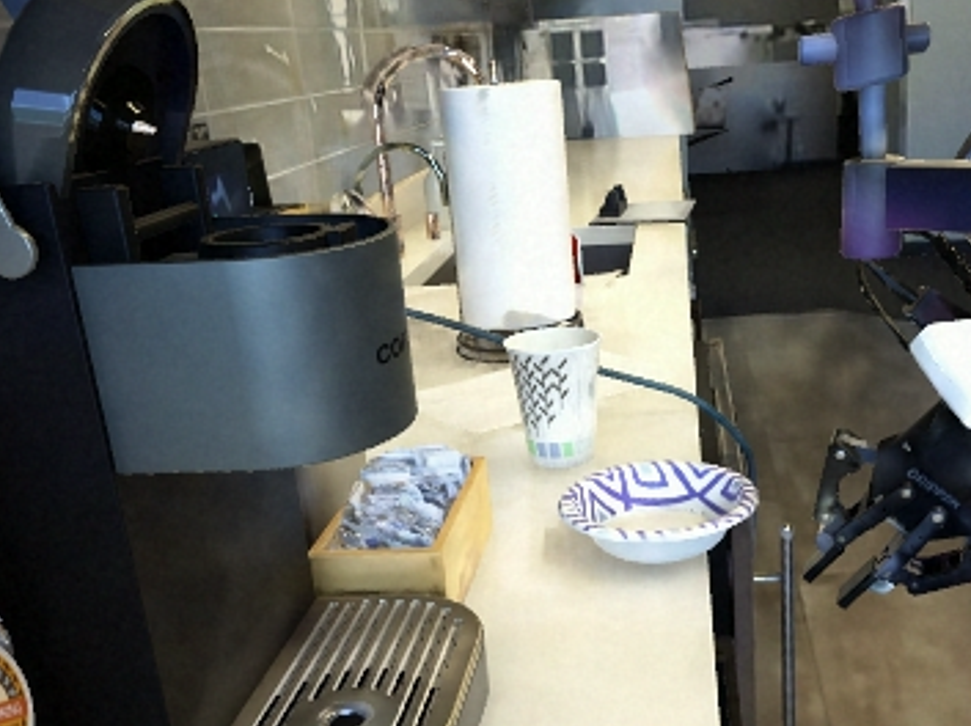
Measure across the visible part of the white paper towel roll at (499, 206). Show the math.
True span ≈ 14.1 cm
Opposite edges: (451, 211), (569, 201)
Span in the image = √((569 - 451)² + (211 - 201)²) = 118 px
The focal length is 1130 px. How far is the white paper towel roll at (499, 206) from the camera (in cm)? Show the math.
Distance = focal length · true span / span in the image = 1130 · 14.1 / 118 = 135.0 cm
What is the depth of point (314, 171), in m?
1.889
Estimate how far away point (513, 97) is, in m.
1.285
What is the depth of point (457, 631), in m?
0.673
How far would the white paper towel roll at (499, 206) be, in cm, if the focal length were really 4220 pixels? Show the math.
Distance = focal length · true span / span in the image = 4220 · 14.1 / 118 = 504.3 cm
